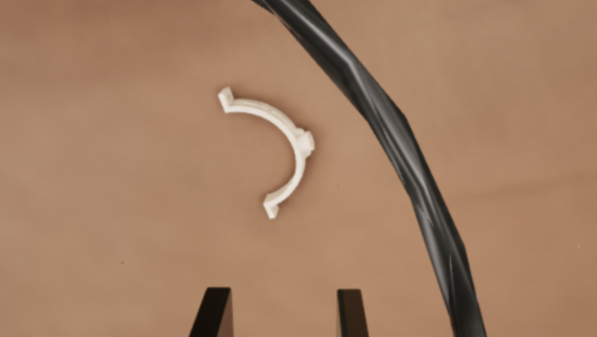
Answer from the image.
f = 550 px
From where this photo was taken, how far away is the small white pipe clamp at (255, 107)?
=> Looks like 54.9 cm.
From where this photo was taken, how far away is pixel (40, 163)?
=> Looks like 64.7 cm.
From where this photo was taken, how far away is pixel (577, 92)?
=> Looks like 50.7 cm.
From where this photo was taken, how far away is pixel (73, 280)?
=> Looks like 72.2 cm.
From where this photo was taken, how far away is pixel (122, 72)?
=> Looks like 57.8 cm.
